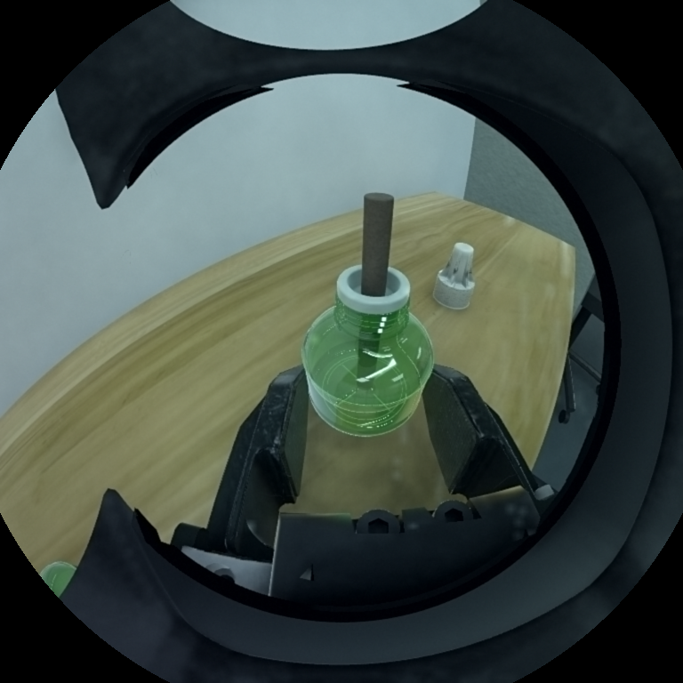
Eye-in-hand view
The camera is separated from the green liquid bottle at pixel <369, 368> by 0.073 m.
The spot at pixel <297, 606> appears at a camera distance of 0.010 m.
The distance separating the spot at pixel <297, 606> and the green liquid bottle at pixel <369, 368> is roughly 0.064 m.
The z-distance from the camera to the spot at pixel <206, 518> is 0.082 m.
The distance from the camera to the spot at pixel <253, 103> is 0.166 m.
